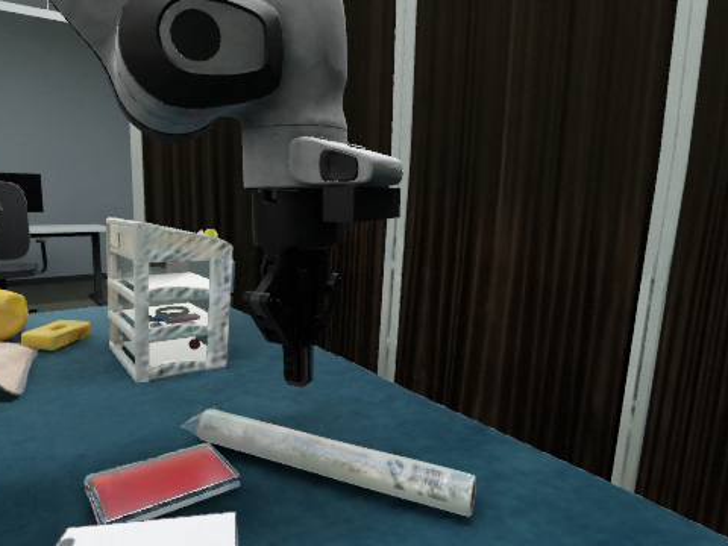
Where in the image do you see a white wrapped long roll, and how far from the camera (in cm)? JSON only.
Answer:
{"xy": [210, 426], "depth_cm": 52.7}

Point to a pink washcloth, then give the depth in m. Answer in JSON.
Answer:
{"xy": [12, 370], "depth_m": 0.710}

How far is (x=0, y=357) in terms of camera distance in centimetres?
72.4

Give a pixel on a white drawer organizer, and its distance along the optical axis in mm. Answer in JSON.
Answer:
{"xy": [182, 304], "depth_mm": 750}

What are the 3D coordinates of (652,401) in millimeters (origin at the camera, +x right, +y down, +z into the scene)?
(454, 204, 816)

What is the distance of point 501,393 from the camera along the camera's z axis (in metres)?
0.990

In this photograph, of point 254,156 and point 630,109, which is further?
point 630,109

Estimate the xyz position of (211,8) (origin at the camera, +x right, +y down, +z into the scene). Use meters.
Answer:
(-0.101, -0.174, 0.309)

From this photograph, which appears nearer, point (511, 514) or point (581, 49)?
point (511, 514)

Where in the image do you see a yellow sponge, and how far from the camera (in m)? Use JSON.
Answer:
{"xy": [59, 337], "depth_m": 0.834}

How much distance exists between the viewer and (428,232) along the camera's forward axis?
1.069 metres

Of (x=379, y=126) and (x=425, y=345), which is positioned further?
(x=379, y=126)

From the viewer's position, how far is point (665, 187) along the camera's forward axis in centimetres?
81.2

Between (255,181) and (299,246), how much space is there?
6.2cm

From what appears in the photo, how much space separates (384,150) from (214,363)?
65.0 centimetres

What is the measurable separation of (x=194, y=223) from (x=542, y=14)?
3.177 feet

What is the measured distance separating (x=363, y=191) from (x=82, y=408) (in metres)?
0.515

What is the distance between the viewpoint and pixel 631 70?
83.0 centimetres

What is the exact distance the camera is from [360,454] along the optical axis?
1.555 feet

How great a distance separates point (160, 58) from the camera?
303 mm

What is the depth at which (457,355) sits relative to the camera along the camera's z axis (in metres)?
1.041
